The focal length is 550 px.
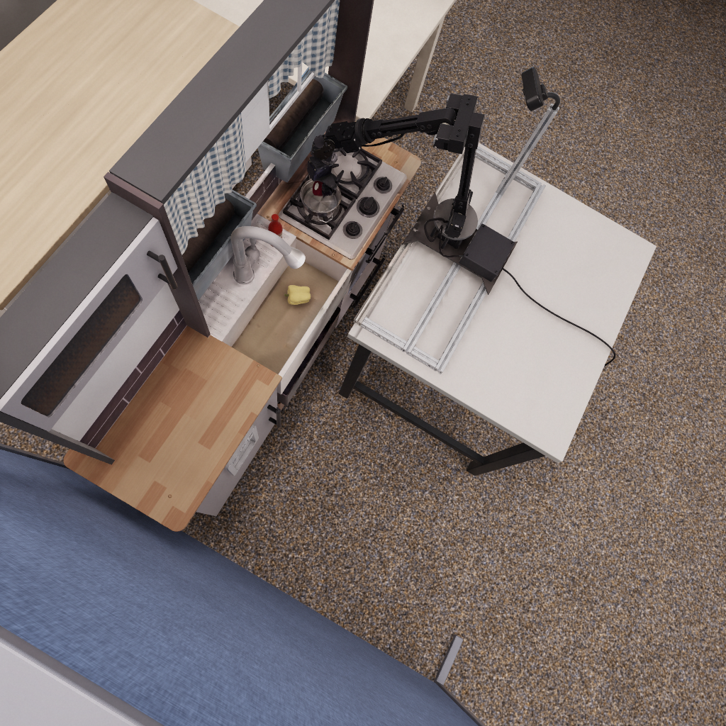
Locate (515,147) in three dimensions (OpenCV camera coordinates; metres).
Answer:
(0.611, -0.867, 2.188)

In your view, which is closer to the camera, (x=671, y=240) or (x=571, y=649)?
(x=571, y=649)

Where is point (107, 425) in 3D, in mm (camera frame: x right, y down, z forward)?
(-527, 128, 1125)

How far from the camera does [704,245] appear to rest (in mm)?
2179

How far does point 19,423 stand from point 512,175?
1142mm

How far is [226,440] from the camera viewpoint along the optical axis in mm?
1176

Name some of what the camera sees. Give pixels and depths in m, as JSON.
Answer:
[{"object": "microwave door", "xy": [55, 363], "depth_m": 0.732}, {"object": "faucet", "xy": [288, 252], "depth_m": 1.117}]

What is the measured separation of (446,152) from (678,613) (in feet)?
5.918

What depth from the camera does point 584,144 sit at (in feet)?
7.357

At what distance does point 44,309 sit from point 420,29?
144.6cm

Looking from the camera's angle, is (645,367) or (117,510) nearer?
(117,510)

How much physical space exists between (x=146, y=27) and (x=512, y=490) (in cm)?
168.6

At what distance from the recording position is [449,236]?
1.229 metres

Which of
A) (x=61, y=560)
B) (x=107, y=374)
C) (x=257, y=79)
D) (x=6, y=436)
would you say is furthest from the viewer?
(x=6, y=436)

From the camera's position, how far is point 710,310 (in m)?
2.091

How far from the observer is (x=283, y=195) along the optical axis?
137.0cm

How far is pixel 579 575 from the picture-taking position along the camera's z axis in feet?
5.667

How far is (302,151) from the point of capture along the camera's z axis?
4.203 feet
